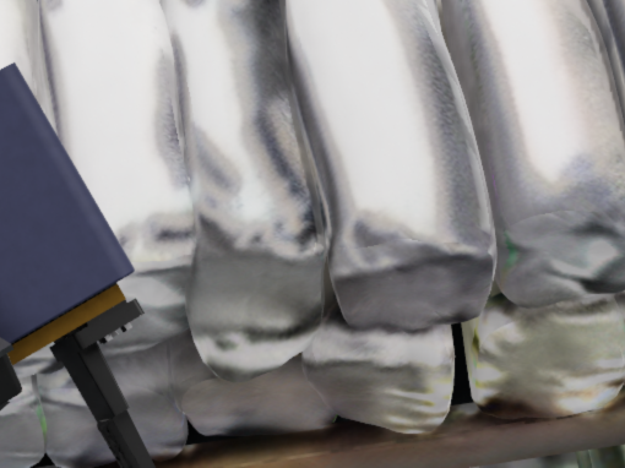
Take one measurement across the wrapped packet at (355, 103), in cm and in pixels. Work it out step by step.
True size ≈ 7.0 cm
Endpoints: (298, 116), (459, 82)
Apparent size = √((459 - 298)² + (116 - 82)²) = 165 px
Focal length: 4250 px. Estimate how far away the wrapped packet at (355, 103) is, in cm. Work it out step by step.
Distance = focal length · true size / apparent size = 4250 · 7.0 / 165 = 180.3 cm
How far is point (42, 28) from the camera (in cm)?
184.0
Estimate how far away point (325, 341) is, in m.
1.793
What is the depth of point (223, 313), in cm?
177.6
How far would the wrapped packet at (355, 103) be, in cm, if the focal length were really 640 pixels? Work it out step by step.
Distance = focal length · true size / apparent size = 640 · 7.0 / 165 = 27.2 cm
